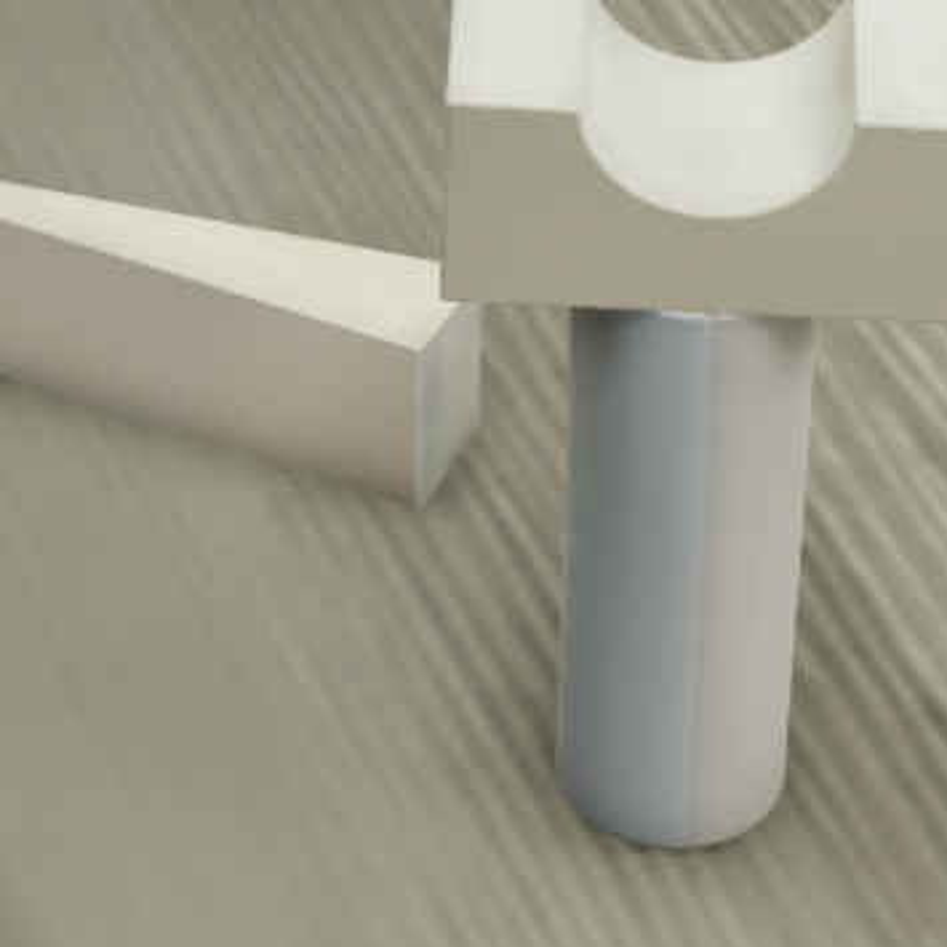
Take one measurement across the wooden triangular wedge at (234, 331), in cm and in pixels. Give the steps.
Actual size ≈ 3.1 cm
Edge pixels: (214, 442), (253, 228)
Size in the image = √((253 - 214)² + (442 - 228)²) = 218 px
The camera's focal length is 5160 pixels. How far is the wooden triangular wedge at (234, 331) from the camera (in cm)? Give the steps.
Depth = focal length × actual size / size in the image = 5160 × 3.1 / 218 = 73.4 cm
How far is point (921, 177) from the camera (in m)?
0.586
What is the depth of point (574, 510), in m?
0.633
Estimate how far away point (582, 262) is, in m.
0.594
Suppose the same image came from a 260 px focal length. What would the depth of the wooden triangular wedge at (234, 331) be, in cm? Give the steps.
Depth = focal length × actual size / size in the image = 260 × 3.1 / 218 = 3.7 cm
